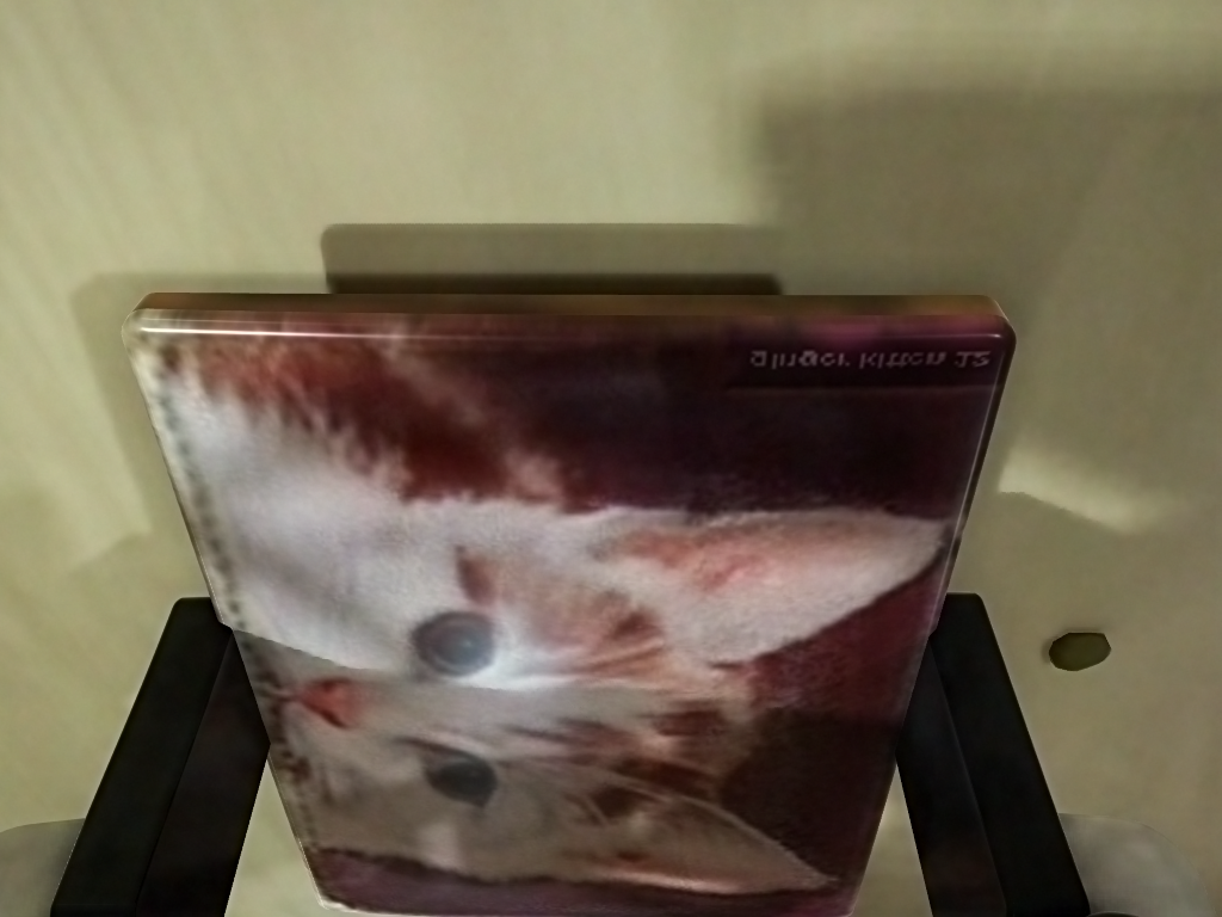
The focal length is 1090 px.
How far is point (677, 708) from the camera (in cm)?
12.1
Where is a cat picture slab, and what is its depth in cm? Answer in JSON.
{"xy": [692, 728], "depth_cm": 12.3}
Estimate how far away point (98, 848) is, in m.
0.094
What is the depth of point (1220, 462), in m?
0.136
